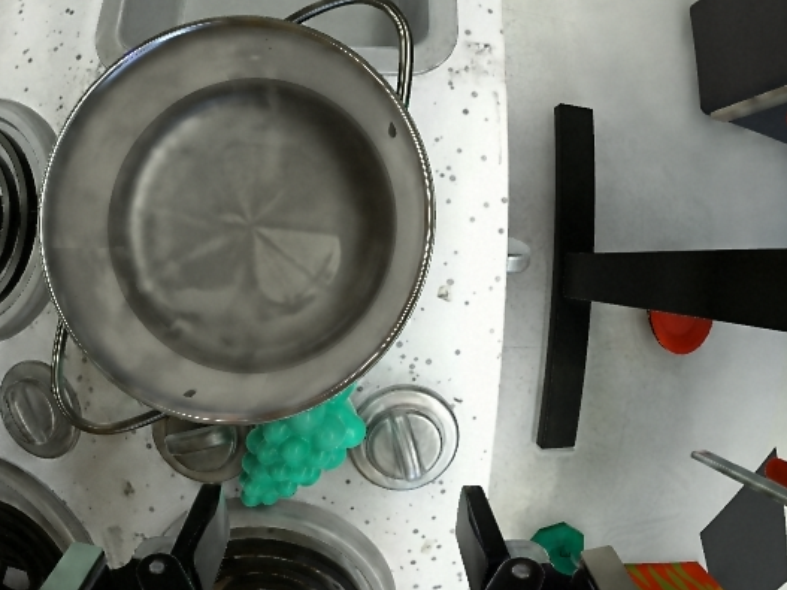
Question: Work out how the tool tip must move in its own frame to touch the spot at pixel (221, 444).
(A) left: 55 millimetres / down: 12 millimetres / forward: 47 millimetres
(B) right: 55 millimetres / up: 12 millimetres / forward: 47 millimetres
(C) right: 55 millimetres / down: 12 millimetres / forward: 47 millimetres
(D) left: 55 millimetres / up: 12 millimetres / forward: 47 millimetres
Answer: A

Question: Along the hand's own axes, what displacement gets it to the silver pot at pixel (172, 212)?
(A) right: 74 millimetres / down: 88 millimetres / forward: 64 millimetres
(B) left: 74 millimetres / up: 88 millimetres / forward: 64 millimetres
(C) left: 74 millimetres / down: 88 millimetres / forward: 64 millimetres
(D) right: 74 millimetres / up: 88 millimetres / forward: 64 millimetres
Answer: B

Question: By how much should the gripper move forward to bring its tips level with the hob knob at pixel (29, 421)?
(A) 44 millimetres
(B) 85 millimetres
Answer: A

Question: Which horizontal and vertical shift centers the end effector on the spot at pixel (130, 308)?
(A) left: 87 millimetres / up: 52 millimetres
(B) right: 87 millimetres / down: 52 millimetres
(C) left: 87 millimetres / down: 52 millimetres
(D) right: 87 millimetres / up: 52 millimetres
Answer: A

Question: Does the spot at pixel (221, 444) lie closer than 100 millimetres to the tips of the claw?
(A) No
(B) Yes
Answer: B

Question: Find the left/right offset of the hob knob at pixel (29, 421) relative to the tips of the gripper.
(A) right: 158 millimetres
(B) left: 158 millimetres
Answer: B

